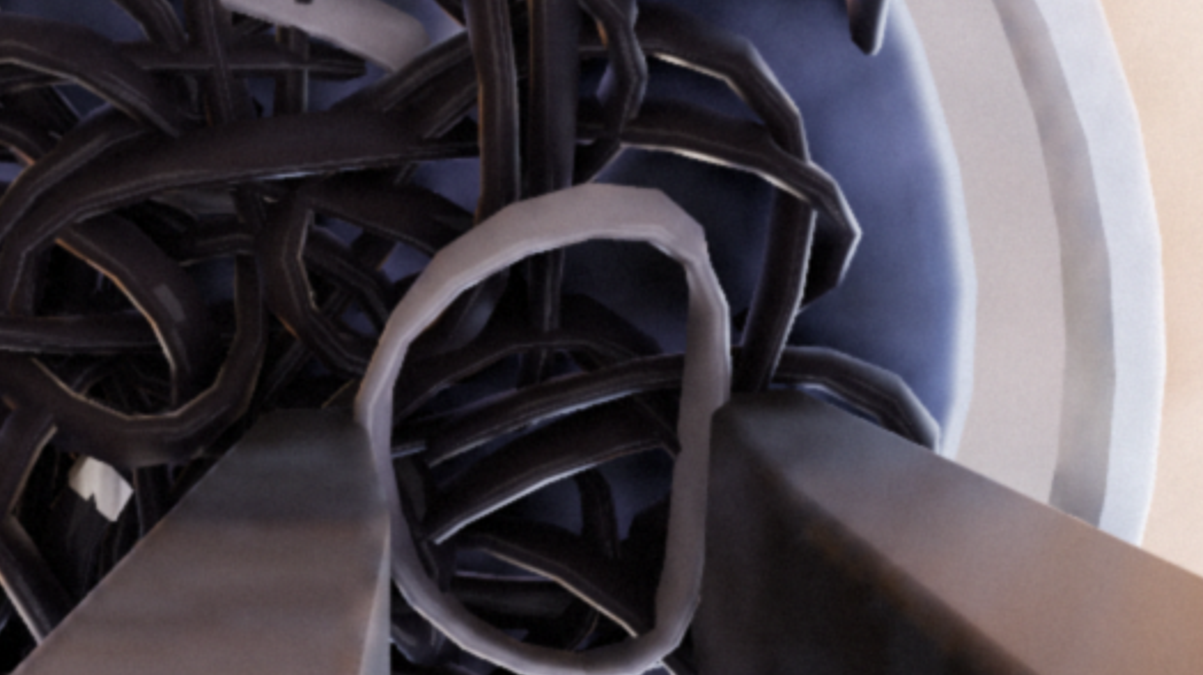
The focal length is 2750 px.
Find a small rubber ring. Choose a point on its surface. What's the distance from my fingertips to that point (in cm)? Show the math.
Where the fingertips would meet: pixel (513, 523), depth ~ 11.7 cm
Small rubber ring: pixel (680, 593), depth ~ 11.4 cm
Forward = object depth - fingertip depth = 11.4 - 11.7 = -0.3 cm
Right of the fingertips ~ 0.7 cm
Down from the fingertips ~ 0.3 cm
Straight-line distance = sqrt(forward**2 + right**2 + down**2) = sqrt((-0.3)**2 + 0.7**2 + 0.3**2) = 0.8 cm
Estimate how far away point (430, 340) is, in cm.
11.1
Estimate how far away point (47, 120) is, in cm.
10.8
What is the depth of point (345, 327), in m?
0.112
